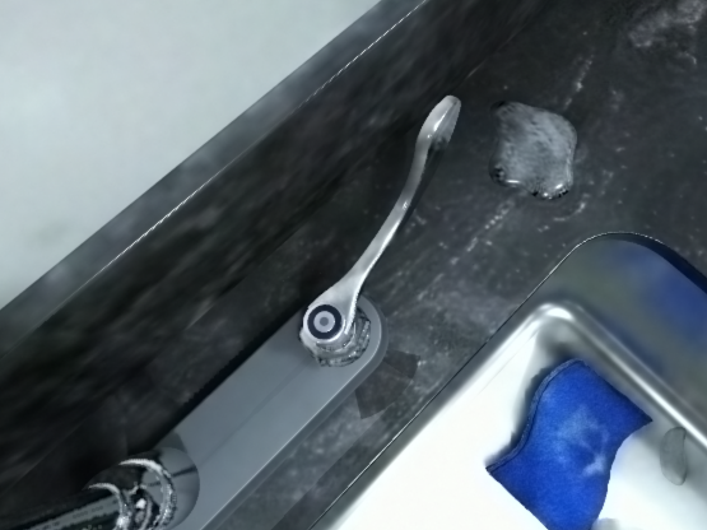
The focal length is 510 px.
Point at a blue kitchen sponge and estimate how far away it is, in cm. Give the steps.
Pixel: (571, 446)
Edges: (529, 512), (611, 386)
Size in pixels = √((611 - 529)² + (512 - 386)²) = 150 px
Real size ≈ 10.9 cm
Depth = focal length × real size / size in pixels = 510 × 10.9 / 150 = 37.1 cm
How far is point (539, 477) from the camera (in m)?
0.371
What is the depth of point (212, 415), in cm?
24.4
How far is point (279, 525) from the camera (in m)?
0.251
